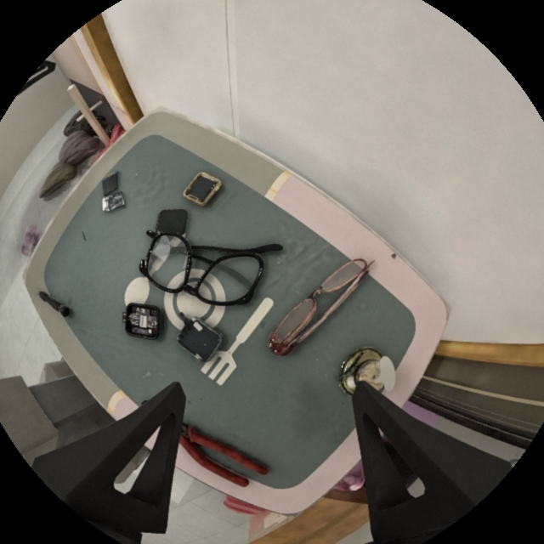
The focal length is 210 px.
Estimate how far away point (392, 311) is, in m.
0.24
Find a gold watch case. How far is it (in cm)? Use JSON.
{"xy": [200, 191], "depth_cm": 24.2}
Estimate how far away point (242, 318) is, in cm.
22.6
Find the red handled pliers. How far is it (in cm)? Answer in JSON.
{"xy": [189, 446], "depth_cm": 17.9}
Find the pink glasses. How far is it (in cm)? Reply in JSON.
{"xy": [307, 308], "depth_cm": 21.6}
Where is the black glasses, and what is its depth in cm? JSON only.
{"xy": [223, 278], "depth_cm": 22.4}
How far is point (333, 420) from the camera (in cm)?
21.0
